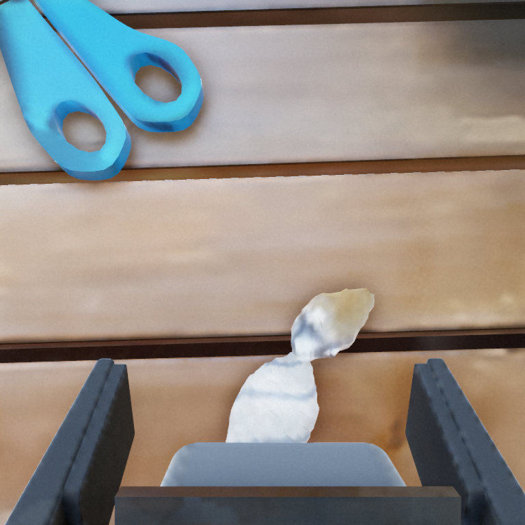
- So if I just push forward from here, do I pass within 5cm of the blue scissors at x=60, y=78?
= no
- sideways move needed to align with point x=168, y=63 (centimetres)? No need to be exact.
= left: 4
- For point x=111, y=79, what's the left/right correction for the gripper (centimetres)? No need to be exact.
= left: 6
- Is the separation between the wrapped candy and the tool tip below 5cm?
= yes
- how far left-right is point x=26, y=121 relative to the hand
I need it in centimetres. No need to be exact.
= left: 8
- How far forward along the gripper's axis does the blue scissors at x=60, y=78 sit relative to the gripper's fingertips (centimetres)? No need to be exact. Just the number.
= 10
